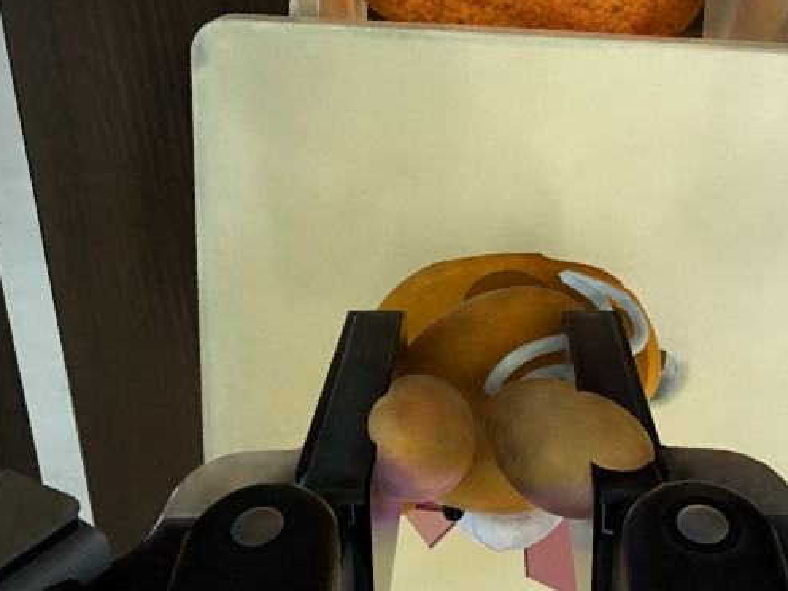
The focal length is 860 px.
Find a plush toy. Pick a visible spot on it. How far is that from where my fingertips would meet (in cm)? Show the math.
Where the fingertips would meet: pixel (481, 373), depth ≈ 11.4 cm
Plush toy: pixel (483, 391), depth ≈ 10.4 cm
Ahead = object depth - fingertip depth = 10.4 - 11.4 = -1.0 cm
Right of the fingertips ≈ 0.0 cm
Down from the fingertips ≈ 0.0 cm
Total distance = √(ahead² + right² + down²) = √((-1.0)² + 0.0² + 0.0²) = 1.0 cm
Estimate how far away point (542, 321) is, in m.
0.111
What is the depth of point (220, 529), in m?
0.068
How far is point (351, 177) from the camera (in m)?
0.177
